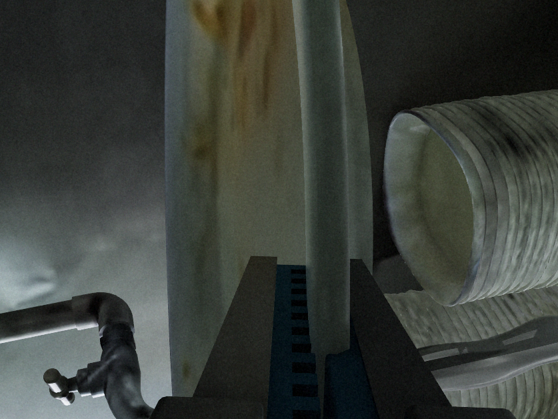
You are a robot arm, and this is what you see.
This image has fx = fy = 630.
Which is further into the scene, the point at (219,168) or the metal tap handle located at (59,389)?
The metal tap handle located at (59,389)
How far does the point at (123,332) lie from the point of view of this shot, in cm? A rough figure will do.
43 centimetres
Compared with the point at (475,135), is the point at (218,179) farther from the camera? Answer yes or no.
No
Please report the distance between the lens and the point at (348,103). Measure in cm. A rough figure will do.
10 centimetres
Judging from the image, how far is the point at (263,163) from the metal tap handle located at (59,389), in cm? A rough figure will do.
30 centimetres
